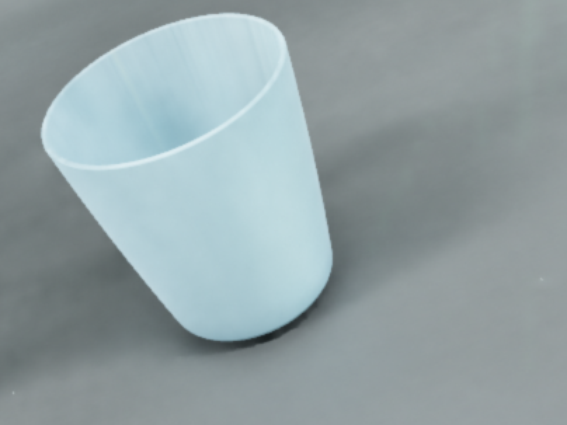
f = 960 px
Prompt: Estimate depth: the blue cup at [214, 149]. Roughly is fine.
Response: 0.25 metres

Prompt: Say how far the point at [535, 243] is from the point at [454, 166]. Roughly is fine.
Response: 0.05 metres

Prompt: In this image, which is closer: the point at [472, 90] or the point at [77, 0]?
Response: the point at [472, 90]

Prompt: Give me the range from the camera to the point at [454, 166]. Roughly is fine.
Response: 0.34 metres

